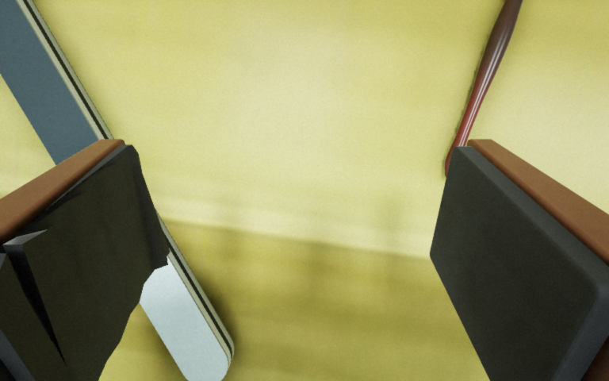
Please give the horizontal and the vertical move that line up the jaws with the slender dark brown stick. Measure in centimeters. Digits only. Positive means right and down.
(7.8, -2.6)

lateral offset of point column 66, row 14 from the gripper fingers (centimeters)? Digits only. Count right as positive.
-9.3

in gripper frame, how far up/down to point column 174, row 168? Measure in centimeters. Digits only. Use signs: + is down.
2.6

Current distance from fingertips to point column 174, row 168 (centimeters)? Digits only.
9.2

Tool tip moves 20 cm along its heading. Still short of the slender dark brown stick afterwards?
No.

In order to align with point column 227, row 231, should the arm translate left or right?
left

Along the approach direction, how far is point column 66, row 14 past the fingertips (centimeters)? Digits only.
9.5

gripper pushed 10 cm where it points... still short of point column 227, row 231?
No.

